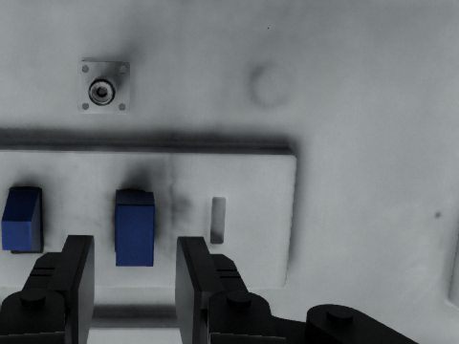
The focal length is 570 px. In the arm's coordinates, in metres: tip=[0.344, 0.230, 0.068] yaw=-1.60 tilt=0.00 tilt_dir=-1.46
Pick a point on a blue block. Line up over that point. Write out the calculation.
Blue block: pixel (25, 232)
Spot straight below the gripper: (134, 239)
Gap right in the picture: about -0.034 m
Gap up in the picture: about 0.002 m
Picture right, in the arm's axes = (cos(yaw), sin(yaw)) = (cos(-1.60), sin(-1.60)) = (-0.029, -1.000)
Picture up, in the arm's axes = (-sin(yaw), cos(yaw)) = (1.000, -0.029)
Move = gap right * picture right + gap up * picture up = -0.034 * (-0.029, -1.000) + 0.002 * (1.000, -0.029) = (0.003, 0.034) m
New position = tip + move = (0.344, 0.230) + (0.003, 0.034) = (0.347, 0.264) m
Length of the move = sqrt(0.003^2 + 0.034^2) = 0.034 m
Already lined up (within 0.02 m)? 0.034 >= 0.02, so no
